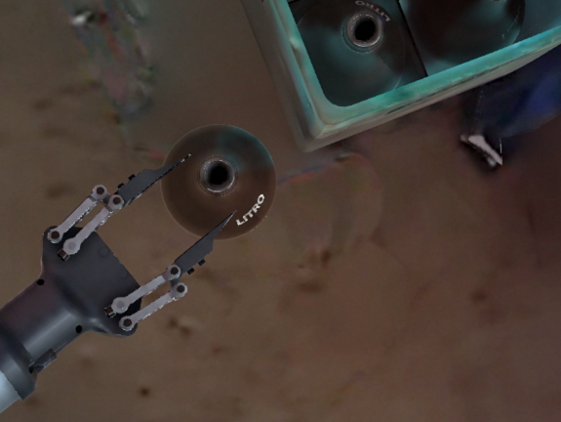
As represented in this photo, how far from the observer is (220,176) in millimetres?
977

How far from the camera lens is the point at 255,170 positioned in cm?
102.3

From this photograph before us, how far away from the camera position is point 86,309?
0.93 meters

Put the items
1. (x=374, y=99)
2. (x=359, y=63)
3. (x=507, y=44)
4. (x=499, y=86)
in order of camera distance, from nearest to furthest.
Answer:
(x=374, y=99) < (x=359, y=63) < (x=507, y=44) < (x=499, y=86)

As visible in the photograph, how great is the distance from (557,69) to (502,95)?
0.05 meters

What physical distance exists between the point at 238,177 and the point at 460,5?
0.21 meters

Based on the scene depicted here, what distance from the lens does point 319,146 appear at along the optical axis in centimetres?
115.7

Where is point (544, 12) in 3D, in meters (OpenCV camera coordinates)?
(0.197, -0.148, 1.023)

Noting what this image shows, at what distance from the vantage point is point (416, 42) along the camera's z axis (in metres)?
1.08

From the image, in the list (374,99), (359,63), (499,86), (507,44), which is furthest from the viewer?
(499,86)

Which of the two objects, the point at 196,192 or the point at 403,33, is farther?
the point at 403,33

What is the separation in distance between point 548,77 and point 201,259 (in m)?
0.41

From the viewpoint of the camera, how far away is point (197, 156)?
1008mm

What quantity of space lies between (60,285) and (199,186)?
12.2cm

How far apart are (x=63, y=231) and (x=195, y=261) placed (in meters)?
0.09

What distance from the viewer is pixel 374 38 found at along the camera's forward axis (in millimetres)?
934

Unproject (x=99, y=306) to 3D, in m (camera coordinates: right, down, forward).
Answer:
(-0.124, 0.065, 0.935)

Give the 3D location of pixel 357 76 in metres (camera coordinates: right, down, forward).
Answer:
(0.057, -0.099, 1.009)

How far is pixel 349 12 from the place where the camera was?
3.320 feet

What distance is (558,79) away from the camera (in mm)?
1214

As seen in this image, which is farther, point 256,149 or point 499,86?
point 499,86

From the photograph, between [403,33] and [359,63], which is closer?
[359,63]
